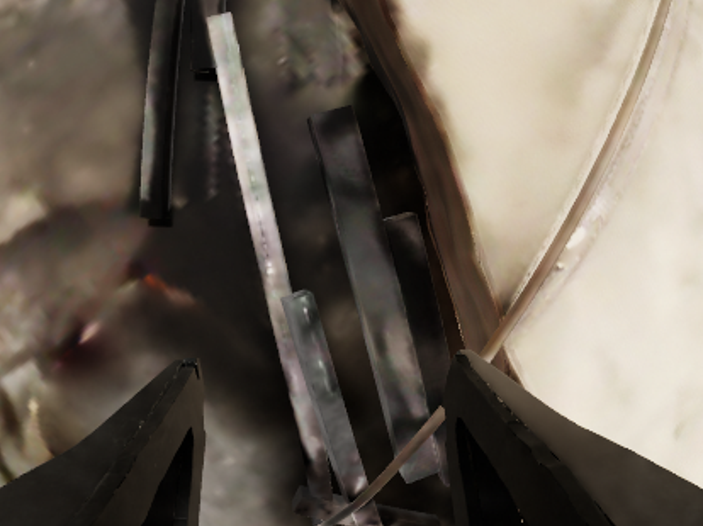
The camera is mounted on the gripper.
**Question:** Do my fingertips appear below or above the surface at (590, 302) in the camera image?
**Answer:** Below

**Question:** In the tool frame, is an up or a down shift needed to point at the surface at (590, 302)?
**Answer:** Down

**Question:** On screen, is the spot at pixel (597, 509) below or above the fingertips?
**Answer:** Below

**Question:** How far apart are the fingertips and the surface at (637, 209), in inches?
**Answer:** 6.4 inches

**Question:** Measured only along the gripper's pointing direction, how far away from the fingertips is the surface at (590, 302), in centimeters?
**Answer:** 7.1 centimeters

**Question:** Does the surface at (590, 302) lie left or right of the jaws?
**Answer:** Right

